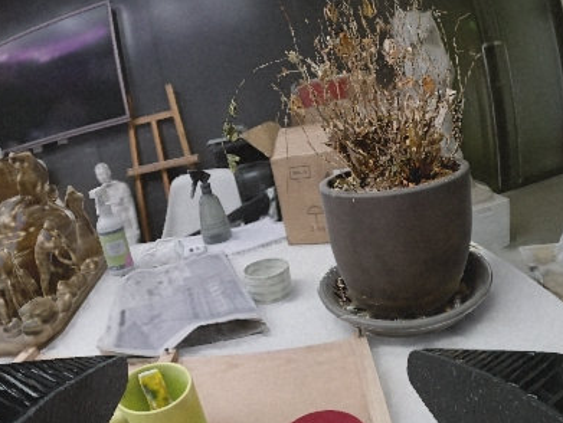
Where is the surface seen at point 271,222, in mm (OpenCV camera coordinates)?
(-30, 32, 1095)

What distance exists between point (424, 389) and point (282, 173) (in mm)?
759

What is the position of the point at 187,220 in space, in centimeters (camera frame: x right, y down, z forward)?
(-50.3, 5.5, 194.9)

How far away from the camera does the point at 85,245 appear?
0.933m

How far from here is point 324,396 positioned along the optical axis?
15.50 inches

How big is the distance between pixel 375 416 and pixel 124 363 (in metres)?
0.312

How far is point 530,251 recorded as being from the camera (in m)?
1.033

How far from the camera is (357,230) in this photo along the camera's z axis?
469mm

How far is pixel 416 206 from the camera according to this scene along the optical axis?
42.7 cm

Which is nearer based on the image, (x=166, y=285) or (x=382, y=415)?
(x=382, y=415)

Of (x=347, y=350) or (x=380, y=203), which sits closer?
(x=380, y=203)

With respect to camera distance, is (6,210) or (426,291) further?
(6,210)

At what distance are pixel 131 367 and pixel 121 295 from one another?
0.852 feet

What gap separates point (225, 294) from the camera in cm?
65.9

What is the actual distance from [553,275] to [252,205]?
1.302 metres

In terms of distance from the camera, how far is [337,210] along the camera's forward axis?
19.20 inches

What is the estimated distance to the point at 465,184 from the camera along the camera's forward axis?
450mm
